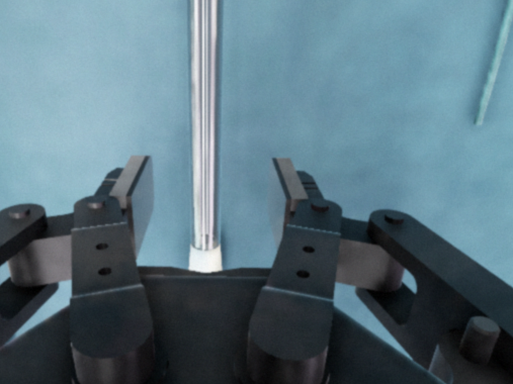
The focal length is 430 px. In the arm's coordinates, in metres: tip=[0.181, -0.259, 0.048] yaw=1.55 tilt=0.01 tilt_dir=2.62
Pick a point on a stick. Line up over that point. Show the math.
Stick: pixel (206, 170)
Going straight down, the gripper lands at: (212, 151)
Error right in the picture ≈ -0.002 m
Error up in the picture ≈ -0.009 m
Picture right, in the arm's axes = (cos(yaw), sin(yaw)) = (cos(1.55), sin(1.55)) = (0.021, 1.000)
Picture up, in the arm's axes = (-sin(yaw), cos(yaw)) = (-1.000, 0.021)
Move = error right * picture right + error up * picture up = -0.002 * (0.021, 1.000) + (-0.009) * (-1.000, 0.021) = (0.009, -0.002) m
Goal = tip + move = (0.181, -0.259) + (0.009, -0.002) = (0.190, -0.261) m
Distance to move = sqrt(0.009^2 + (-0.002)^2) = 0.009 m
Lined up before the move (within 0.02 m)? 0.009 < 0.02, so yes
